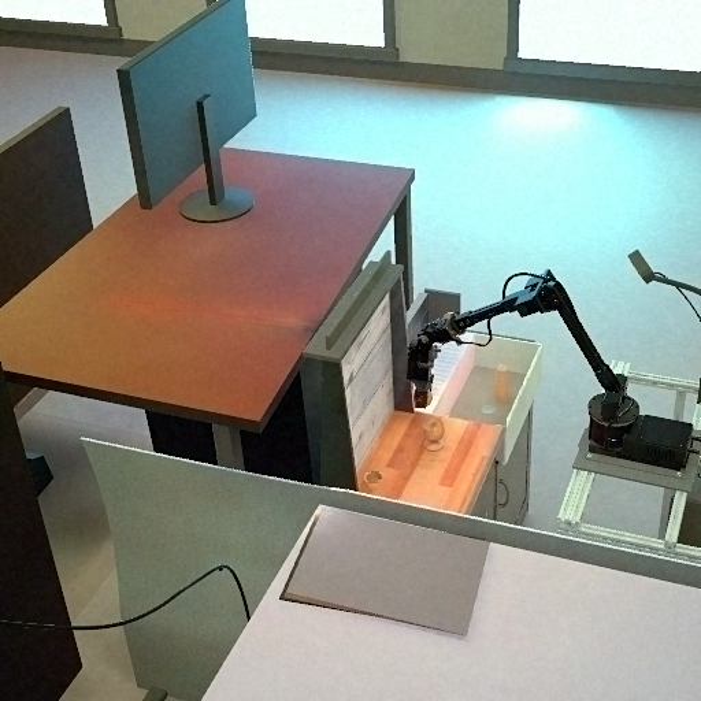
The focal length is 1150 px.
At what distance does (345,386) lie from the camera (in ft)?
7.271

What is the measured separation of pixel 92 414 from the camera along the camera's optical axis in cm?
350.7

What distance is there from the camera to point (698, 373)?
3.515 metres

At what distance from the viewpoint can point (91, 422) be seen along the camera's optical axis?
11.391ft

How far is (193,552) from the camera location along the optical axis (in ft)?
7.652

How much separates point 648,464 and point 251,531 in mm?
780

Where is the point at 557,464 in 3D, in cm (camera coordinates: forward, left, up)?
(319.1, -57.5, -31.7)

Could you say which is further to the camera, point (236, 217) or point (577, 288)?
point (577, 288)

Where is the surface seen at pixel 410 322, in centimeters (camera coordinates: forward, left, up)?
(266.5, -13.8, 6.5)

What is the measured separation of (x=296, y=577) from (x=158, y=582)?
628mm

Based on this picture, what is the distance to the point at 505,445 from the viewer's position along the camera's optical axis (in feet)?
8.197

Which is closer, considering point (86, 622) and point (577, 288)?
point (86, 622)

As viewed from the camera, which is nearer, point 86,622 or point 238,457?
point 238,457

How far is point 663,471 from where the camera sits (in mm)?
2213

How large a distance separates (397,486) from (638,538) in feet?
1.604

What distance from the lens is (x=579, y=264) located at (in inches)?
161.31

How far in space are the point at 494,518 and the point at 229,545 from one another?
2.182 ft
